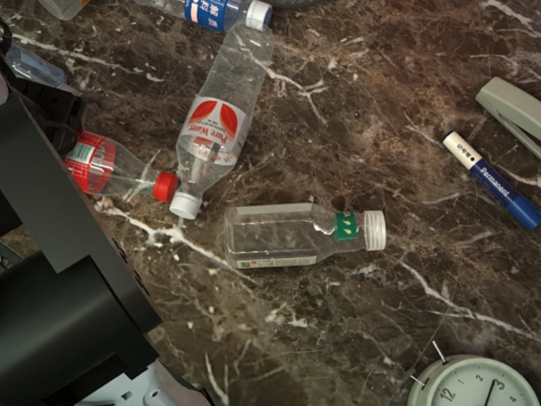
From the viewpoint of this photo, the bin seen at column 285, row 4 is 30.9 inches away.
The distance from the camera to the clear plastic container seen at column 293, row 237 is 25.5 inches.
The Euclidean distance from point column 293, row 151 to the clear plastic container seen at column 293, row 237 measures 5.0 inches.
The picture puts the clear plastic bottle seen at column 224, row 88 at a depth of 27.1 inches.
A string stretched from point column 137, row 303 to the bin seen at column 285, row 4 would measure 22.4 inches.
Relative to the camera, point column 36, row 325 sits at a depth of 11.2 inches.
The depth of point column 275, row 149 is 29.0 inches.
